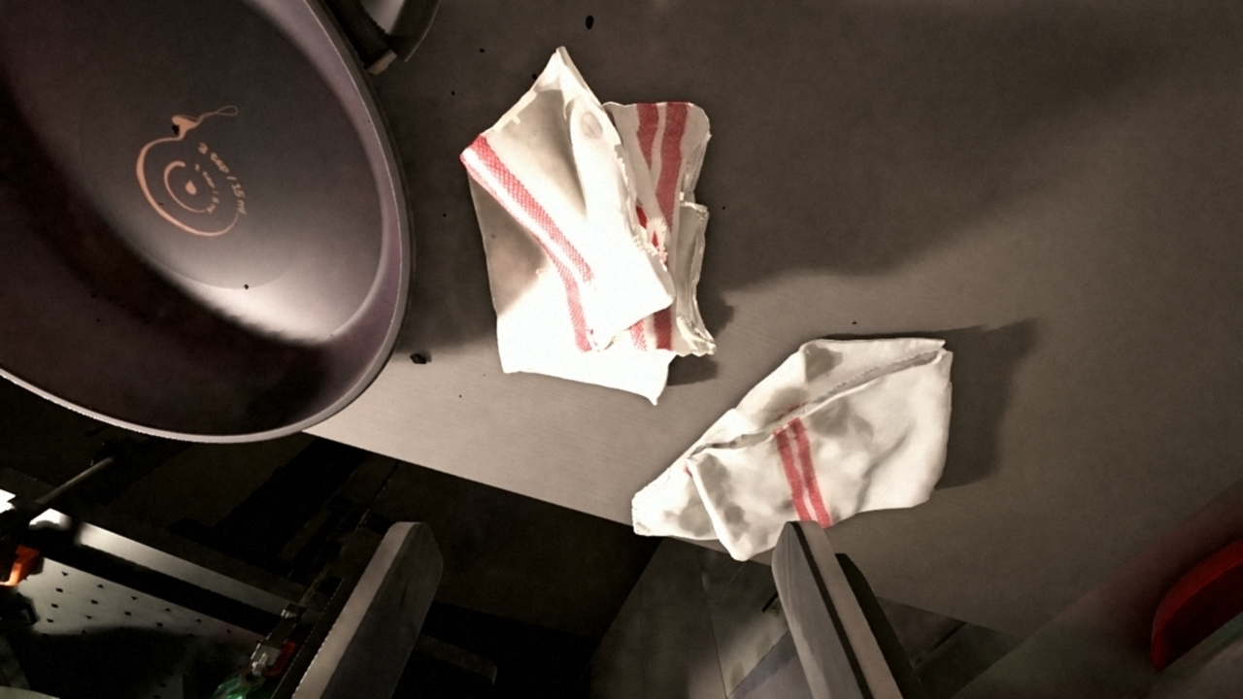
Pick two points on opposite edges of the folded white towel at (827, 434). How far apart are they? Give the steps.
Actual span ≈ 25.8 cm
Edge pixels: (634, 497), (951, 395)
Apparent span = √((951 − 634)² + (497 − 395)²) = 333 px
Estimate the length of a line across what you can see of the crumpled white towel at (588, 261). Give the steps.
Actual span ≈ 19.0 cm
Edge pixels: (584, 80), (591, 383)
Apparent span = √((591 − 584)² + (383 − 80)²) = 303 px
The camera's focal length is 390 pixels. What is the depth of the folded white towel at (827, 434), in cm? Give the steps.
Distance from the camera = focal length × actual span ÷ apparent span = 390 × 25.8 ÷ 333 = 30.2 cm
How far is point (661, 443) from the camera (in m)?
0.329
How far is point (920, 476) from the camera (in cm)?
31.7
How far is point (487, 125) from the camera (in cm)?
23.4
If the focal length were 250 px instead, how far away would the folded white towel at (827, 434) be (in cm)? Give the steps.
Distance from the camera = focal length × actual span ÷ apparent span = 250 × 25.8 ÷ 333 = 19.4 cm
